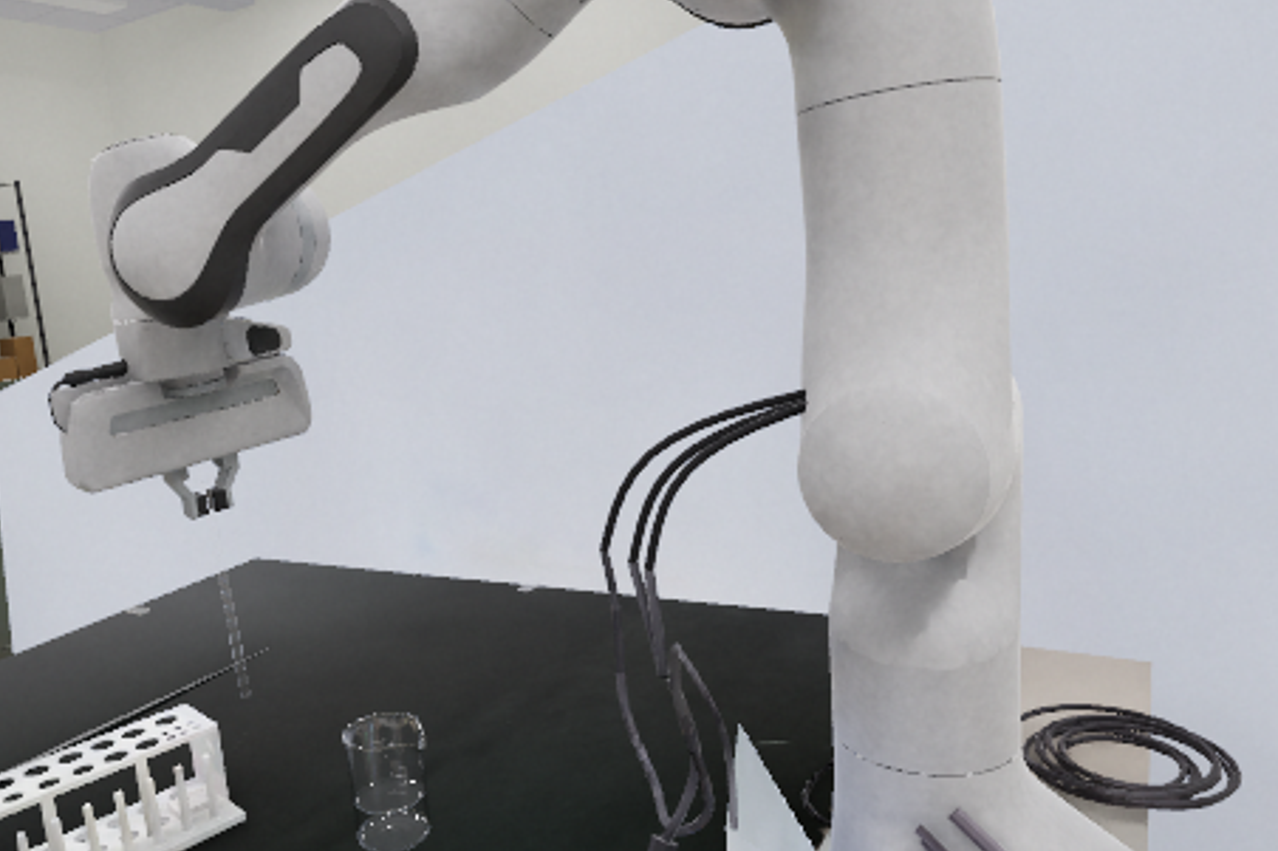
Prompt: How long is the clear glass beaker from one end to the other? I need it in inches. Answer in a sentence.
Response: Based on the photo, the length of the clear glass beaker is estimated at 4.6 in.

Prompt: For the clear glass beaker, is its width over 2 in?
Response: yes

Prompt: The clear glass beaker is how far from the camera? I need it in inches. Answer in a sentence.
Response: Relative to the camera, the clear glass beaker sits at a depth of 32.6 in.

